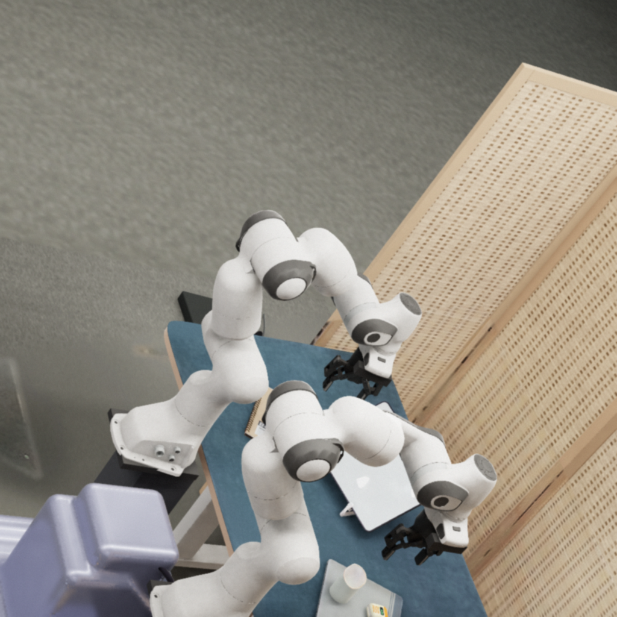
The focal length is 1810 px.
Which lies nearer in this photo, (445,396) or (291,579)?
(291,579)

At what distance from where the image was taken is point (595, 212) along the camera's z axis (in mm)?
4868

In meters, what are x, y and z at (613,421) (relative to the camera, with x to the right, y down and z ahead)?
(0.802, 0.297, 4.751)

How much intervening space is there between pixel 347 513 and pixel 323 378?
48.1 centimetres

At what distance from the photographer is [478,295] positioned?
5039 millimetres

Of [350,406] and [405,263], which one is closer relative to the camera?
[350,406]

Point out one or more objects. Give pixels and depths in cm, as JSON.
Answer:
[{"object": "white container", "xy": [353, 576], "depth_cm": 427.0}]

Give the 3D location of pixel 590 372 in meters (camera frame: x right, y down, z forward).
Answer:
(0.756, 0.172, 4.839)

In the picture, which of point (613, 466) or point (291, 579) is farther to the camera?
point (613, 466)

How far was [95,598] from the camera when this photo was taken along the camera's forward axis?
403.7cm

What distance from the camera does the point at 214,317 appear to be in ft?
13.125

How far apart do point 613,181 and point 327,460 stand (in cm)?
165.9

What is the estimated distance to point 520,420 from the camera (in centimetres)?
503.5

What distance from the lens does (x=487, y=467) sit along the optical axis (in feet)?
12.566

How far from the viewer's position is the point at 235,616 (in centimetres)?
390.8

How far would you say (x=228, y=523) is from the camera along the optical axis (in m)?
4.261

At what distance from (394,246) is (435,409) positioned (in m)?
0.724

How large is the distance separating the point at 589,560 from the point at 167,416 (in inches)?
49.61
